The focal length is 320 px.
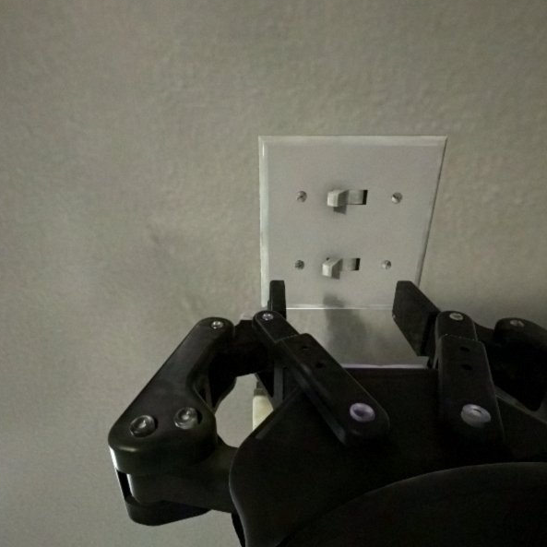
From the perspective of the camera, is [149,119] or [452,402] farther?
[149,119]

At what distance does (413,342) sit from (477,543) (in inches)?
4.66

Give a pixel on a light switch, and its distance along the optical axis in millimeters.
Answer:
(346,196), 204 millimeters

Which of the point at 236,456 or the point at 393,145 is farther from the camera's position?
the point at 393,145

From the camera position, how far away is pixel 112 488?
0.318 meters

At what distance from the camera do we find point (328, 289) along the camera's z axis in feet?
0.756

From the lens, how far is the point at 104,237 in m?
0.223

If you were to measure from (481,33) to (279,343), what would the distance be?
20.4 cm

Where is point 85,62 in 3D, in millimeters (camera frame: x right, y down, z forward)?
(-106, -119, 185)

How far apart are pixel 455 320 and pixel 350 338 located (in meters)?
0.136

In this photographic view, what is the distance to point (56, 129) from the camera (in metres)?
0.198

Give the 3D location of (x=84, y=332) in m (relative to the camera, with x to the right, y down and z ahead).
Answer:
(-0.147, 0.046, 0.251)

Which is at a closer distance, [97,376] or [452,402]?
[452,402]

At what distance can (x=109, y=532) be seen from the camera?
13.57 inches

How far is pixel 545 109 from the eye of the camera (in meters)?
0.192

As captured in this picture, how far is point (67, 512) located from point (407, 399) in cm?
41.4

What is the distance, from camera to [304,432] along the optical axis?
74 millimetres

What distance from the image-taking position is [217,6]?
176 millimetres
